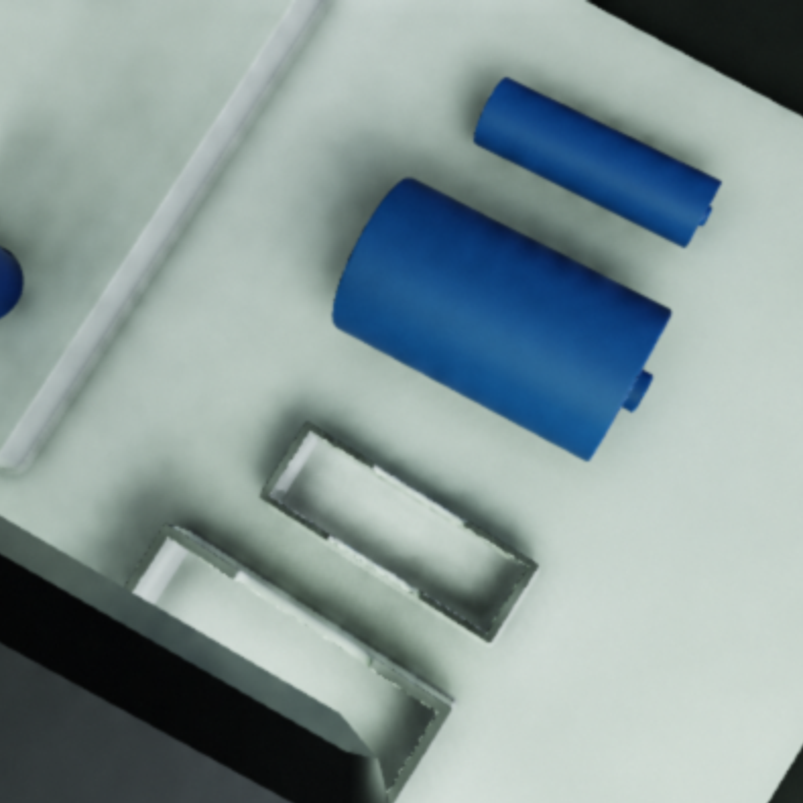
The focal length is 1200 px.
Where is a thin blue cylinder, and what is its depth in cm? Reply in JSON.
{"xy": [590, 151], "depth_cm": 24.0}
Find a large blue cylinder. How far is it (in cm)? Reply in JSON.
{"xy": [397, 299], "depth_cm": 22.4}
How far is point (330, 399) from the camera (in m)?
0.254
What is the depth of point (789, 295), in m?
0.247
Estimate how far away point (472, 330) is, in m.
0.221
